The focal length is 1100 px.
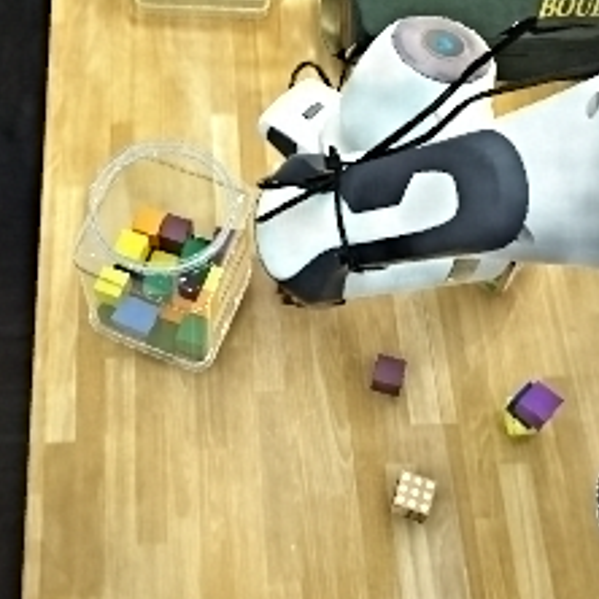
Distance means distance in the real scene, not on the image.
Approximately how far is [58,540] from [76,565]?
1.03 inches

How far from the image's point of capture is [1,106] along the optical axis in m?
2.000

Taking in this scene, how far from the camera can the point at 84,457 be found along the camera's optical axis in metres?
0.976

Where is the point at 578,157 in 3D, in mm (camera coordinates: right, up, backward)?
(130, 67, -528)

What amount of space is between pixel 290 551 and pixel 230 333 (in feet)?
0.658

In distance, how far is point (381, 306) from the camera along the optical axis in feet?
3.442

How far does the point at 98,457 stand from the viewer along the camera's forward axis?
3.204ft

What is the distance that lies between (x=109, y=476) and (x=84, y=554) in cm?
6.8

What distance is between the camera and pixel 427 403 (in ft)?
3.321

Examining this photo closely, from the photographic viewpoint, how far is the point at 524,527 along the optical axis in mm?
972

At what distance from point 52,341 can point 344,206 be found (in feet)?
1.504

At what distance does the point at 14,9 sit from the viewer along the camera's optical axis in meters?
2.098

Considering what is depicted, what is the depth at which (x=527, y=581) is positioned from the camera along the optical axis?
3.129 feet

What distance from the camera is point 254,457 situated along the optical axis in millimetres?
984

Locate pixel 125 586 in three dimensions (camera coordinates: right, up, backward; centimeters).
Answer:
(-14.5, -23.6, -93.4)

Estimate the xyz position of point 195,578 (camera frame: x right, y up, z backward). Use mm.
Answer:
(-88, -228, -940)
